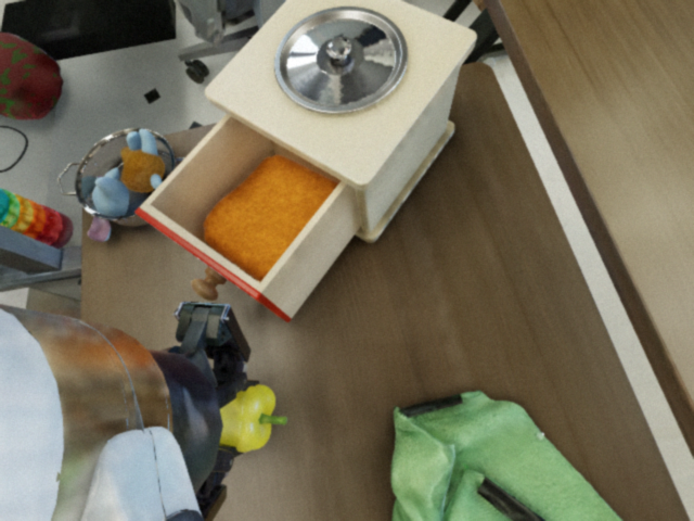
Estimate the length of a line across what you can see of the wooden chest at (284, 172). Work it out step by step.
Real size ≈ 27.0 cm
Edge pixels: (197, 294), (407, 3)
Size in pixels = sqrt((407 - 197)^2 + (294 - 3)^2) = 359 px
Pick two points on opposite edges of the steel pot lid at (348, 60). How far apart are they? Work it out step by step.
Real size ≈ 9.7 cm
Edge pixels: (274, 60), (407, 60)
Size in pixels = 407 - 274 = 133 px
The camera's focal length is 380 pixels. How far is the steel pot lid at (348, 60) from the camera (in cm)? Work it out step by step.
Depth = focal length * real size / size in pixels = 380 * 9.7 / 133 = 27.7 cm
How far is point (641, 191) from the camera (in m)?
0.211
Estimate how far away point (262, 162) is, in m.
0.338
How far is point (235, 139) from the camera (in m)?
0.307
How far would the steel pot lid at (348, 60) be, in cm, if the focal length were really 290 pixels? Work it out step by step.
Depth = focal length * real size / size in pixels = 290 * 9.7 / 133 = 21.2 cm
